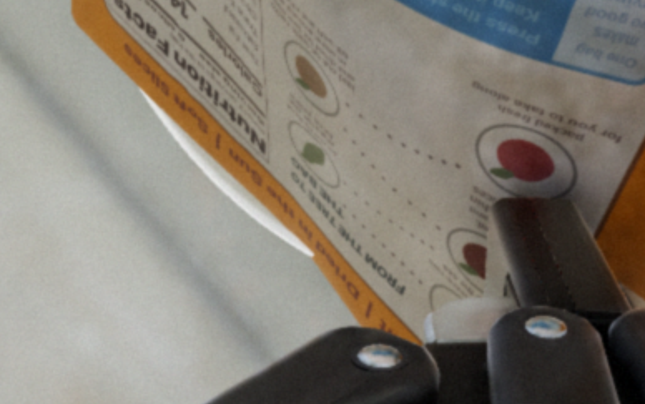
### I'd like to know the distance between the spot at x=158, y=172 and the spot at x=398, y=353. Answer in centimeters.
approximately 18.0 cm

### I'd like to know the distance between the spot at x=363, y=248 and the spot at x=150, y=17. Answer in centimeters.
approximately 6.7 cm

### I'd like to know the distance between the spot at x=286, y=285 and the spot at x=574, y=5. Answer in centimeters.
approximately 12.0 cm

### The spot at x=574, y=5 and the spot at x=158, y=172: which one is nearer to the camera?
the spot at x=574, y=5

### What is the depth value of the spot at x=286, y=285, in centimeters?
approximately 25.3 cm

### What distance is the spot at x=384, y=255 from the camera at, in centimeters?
approximately 21.1 cm

